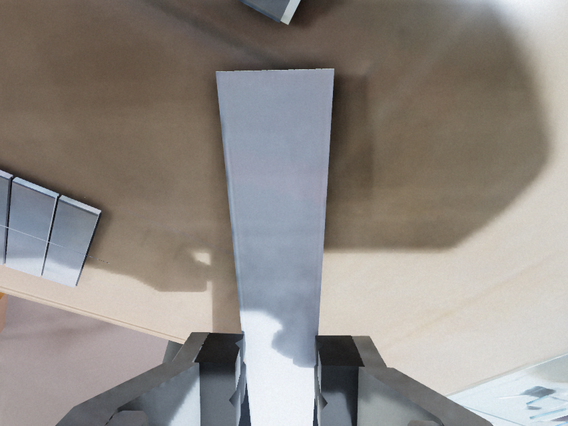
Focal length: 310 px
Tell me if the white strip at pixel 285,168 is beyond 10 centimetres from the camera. No.
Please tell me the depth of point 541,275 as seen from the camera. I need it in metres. Depth: 0.104 metres.
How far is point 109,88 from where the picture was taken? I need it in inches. 2.5 inches, roughly.
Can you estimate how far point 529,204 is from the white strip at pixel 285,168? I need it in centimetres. Close to 6.8 centimetres.
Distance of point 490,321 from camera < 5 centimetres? No.
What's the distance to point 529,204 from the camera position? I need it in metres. Around 0.084 metres.
